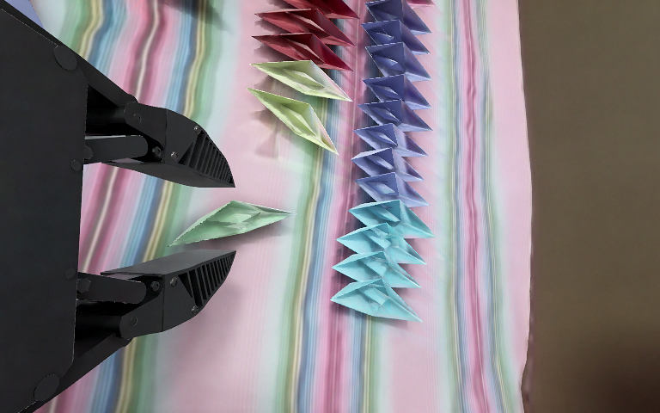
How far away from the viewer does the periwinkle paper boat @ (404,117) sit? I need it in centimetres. 30.5 cm
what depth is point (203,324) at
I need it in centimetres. 20.7 cm
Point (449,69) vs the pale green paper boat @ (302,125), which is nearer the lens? the pale green paper boat @ (302,125)
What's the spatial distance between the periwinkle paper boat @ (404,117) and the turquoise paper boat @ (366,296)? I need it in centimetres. 17.9 cm
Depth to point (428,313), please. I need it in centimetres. 29.1 cm
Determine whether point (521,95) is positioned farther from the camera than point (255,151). yes
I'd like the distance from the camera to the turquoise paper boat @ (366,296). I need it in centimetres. 26.3 cm
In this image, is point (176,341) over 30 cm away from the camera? no
